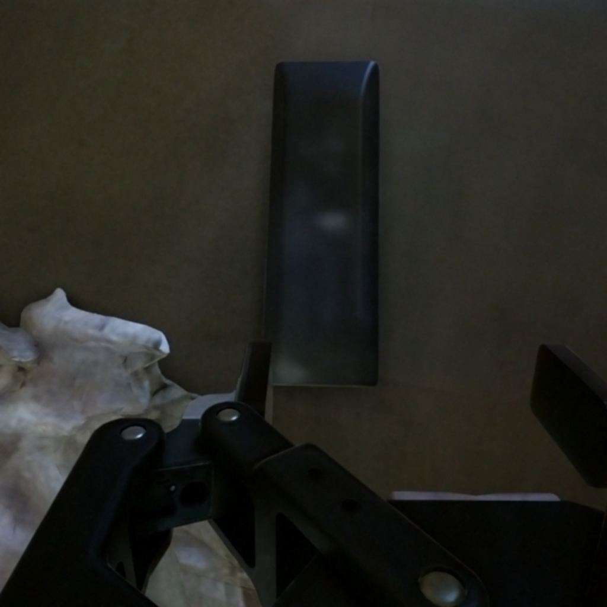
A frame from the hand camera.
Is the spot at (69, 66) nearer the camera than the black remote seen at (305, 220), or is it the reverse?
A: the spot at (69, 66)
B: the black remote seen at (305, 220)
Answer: B: the black remote seen at (305, 220)
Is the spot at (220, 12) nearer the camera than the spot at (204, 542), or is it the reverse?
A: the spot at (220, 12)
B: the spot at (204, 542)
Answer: B: the spot at (204, 542)
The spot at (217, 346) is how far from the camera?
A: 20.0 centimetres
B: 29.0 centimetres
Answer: B: 29.0 centimetres
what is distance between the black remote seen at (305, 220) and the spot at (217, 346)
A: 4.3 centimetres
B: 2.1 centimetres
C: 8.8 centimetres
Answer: C: 8.8 centimetres
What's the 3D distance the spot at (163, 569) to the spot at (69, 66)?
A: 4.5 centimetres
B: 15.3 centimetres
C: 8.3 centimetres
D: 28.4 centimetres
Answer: D: 28.4 centimetres
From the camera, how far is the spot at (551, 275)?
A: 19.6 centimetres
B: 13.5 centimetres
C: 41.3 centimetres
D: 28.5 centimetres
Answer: D: 28.5 centimetres
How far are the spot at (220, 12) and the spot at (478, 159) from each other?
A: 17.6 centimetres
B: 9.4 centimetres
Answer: A: 17.6 centimetres
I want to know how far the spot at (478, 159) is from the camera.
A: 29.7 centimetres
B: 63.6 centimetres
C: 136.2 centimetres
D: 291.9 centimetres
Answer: A: 29.7 centimetres
